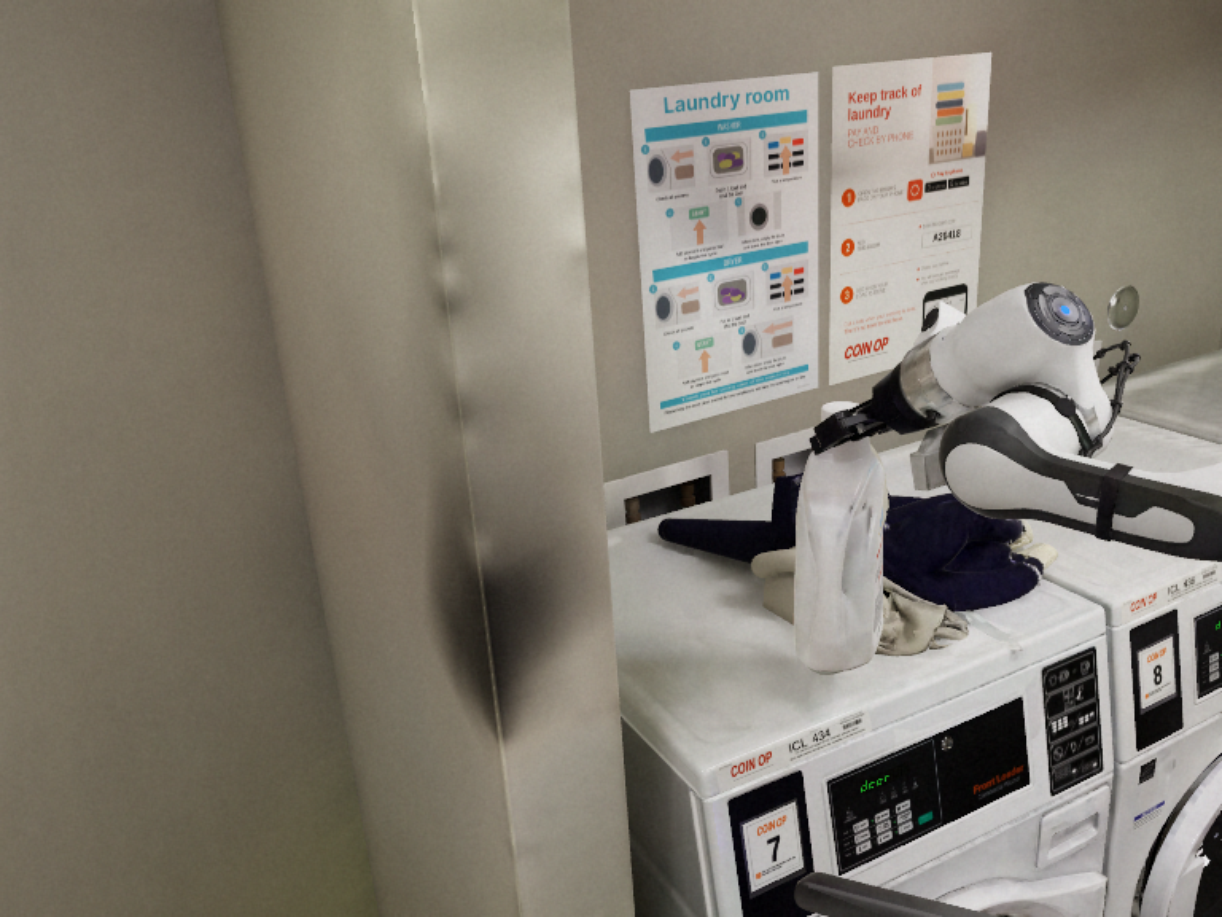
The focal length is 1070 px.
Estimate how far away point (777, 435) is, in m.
2.160
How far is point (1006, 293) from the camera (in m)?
0.984
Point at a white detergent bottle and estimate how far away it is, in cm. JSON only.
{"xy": [856, 515], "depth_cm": 122.4}
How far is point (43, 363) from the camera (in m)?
1.442
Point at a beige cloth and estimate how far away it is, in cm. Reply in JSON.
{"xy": [917, 621], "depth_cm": 145.4}
